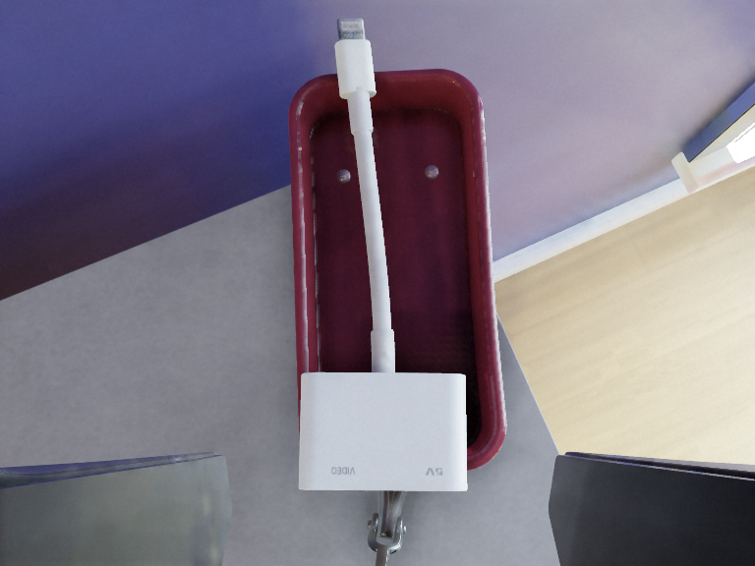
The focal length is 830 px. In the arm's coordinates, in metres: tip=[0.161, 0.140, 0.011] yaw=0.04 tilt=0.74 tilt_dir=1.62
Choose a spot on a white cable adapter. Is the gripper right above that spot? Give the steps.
White cable adapter: pixel (339, 409)
Spot straight below the gripper: (389, 463)
Gap right in the picture ≈ -0.012 m
Gap up in the picture ≈ 0.011 m
Picture right, in the arm's axes = (cos(yaw), sin(yaw)) = (cos(0.04), sin(0.04)) = (0.999, 0.040)
Picture up, in the arm's axes = (-sin(yaw), cos(yaw)) = (-0.040, 0.999)
Move = gap right × picture right + gap up × picture up = -0.012 × (0.999, 0.040) + 0.011 × (-0.040, 0.999) = (-0.012, 0.011) m
Target = tip + move = (0.161, 0.140) + (-0.012, 0.011) = (0.149, 0.151) m
Distance to move = √((-0.012)² + 0.011²) = 0.016 m
Lined up (within 0.02 m)? 0.016 < 0.02, so yes
